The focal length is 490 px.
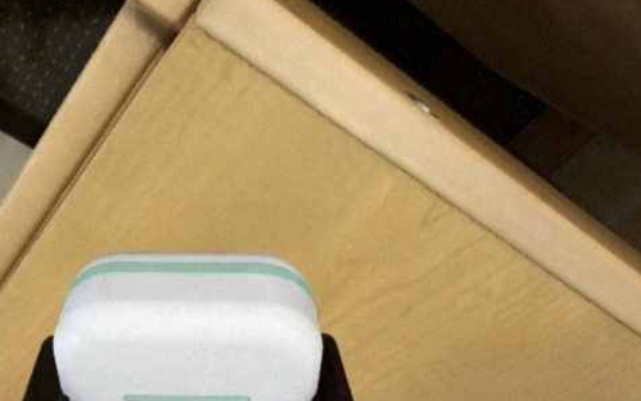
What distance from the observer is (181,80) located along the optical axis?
5.50 inches

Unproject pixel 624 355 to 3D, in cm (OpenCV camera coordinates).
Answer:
(11.5, 5.9, 24.5)

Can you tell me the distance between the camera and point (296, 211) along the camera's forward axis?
175 millimetres

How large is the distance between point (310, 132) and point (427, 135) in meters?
0.036

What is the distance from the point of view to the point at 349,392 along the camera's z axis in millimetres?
86

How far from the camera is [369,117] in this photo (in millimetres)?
157

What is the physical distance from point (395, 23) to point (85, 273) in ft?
2.979

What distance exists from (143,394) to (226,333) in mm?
18

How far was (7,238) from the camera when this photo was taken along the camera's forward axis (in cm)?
19.5

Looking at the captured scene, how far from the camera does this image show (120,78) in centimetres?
16.8

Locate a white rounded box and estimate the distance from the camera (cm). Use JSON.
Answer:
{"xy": [218, 393], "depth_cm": 7.8}

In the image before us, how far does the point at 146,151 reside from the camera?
150 mm

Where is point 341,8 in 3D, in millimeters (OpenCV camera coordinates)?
(25, -346, 863)

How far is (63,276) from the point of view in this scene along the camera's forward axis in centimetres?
17.1
